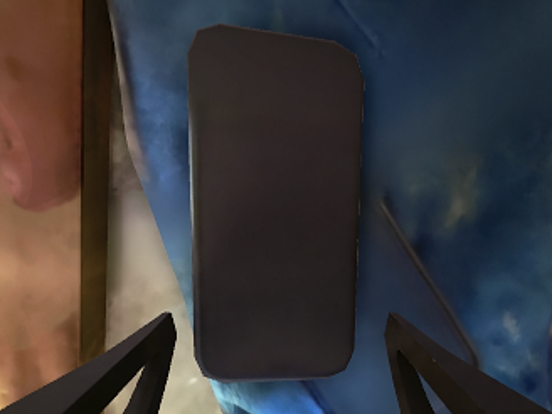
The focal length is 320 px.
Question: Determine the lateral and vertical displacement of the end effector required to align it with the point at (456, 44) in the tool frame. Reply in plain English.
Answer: It's 8.2 centimeters to the right and 10.0 centimeters up.

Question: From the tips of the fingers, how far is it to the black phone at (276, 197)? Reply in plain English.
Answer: roughly 5.5 centimeters

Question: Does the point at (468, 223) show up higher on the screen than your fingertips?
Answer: Yes.

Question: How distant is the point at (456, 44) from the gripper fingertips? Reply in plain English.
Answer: It measures 15.1 centimeters.

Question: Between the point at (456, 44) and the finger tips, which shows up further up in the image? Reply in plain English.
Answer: The point at (456, 44) is further up in the image.

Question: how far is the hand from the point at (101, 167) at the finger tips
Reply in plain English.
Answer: Roughly 12.0 centimeters.

